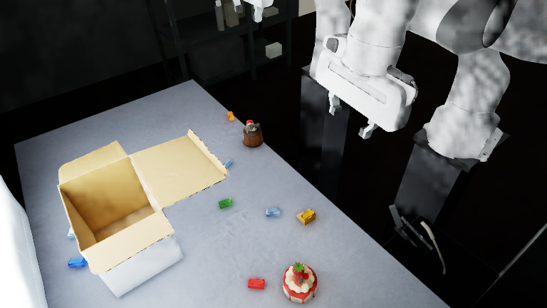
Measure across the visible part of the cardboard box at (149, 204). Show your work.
Real size ~ 30.7 cm
Edges: (111, 142), (182, 258)
Apparent size = sqrt((182 - 111)**2 + (258 - 142)**2) = 136 px
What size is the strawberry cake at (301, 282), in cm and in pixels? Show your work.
Real size ~ 6.3 cm
Edges: (282, 279), (316, 286)
Apparent size = sqrt((316 - 282)**2 + (286 - 279)**2) = 35 px
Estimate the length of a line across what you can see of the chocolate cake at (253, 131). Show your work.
Real size ~ 7.7 cm
Edges: (253, 121), (253, 148)
Apparent size = 148 - 121 = 27 px
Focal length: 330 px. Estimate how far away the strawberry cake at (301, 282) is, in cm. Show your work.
Depth = focal length * real size / apparent size = 330 * 6.3 / 35 = 59.4 cm
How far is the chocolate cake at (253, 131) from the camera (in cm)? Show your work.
Depth = focal length * real size / apparent size = 330 * 7.7 / 27 = 94.1 cm
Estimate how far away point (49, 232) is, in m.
0.75
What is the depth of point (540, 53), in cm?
62.1
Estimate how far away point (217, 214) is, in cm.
77.4
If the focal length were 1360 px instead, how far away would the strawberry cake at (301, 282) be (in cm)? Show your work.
Depth = focal length * real size / apparent size = 1360 * 6.3 / 35 = 244.8 cm
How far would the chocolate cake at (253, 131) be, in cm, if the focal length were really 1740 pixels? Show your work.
Depth = focal length * real size / apparent size = 1740 * 7.7 / 27 = 496.2 cm
